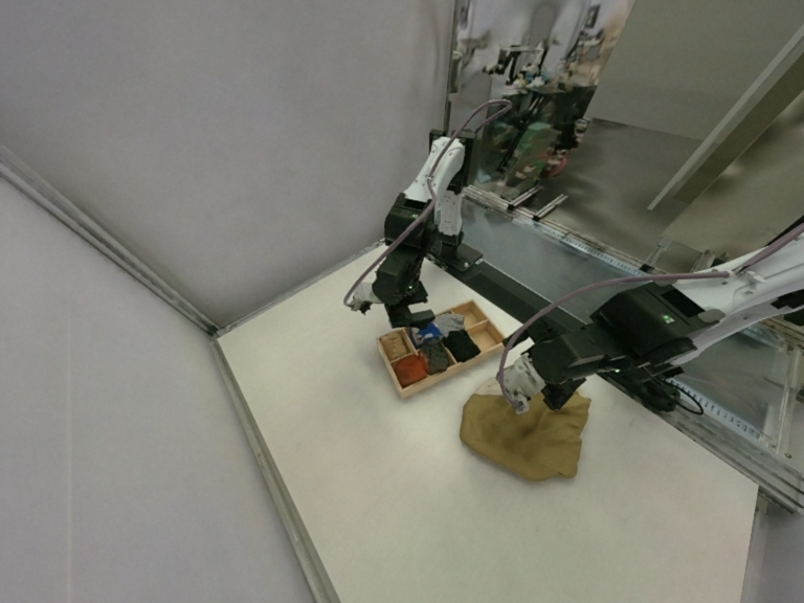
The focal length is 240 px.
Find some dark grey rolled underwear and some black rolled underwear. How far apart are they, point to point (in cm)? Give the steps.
Dark grey rolled underwear: pixel (436, 358), depth ≈ 58.7 cm
Black rolled underwear: pixel (465, 352), depth ≈ 57.9 cm
Difference in the image plane ≈ 7.2 cm
Depth difference = 58.7 − 57.9 = 0.8 cm
Straight-line distance = √(difference in the image plane² + depth difference²) = √(7.2² + 0.8²) = 7.2 cm
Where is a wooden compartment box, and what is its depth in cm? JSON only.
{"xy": [479, 319], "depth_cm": 70.9}
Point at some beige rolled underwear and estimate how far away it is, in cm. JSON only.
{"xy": [394, 348], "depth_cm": 62.3}
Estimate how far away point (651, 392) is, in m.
0.57
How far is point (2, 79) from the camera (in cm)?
34.4
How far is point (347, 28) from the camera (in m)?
0.56
